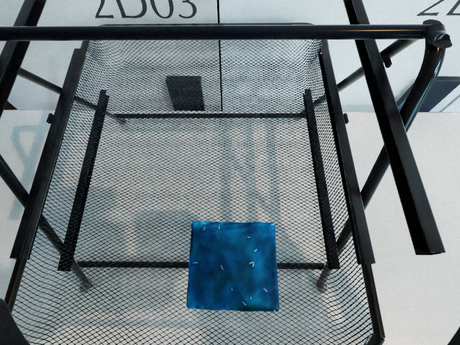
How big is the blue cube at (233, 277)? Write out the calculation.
Actual size ≈ 5.5 cm
Edges: (232, 310), (237, 222)
Size in pixels = √((237 - 232)² + (310 - 222)²) = 88 px
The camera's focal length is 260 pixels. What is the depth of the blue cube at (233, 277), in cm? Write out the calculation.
Depth = focal length × actual size / size in pixels = 260 × 5.5 / 88 = 16.2 cm
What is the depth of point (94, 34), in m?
0.149
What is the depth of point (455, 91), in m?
0.409
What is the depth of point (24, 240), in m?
0.205
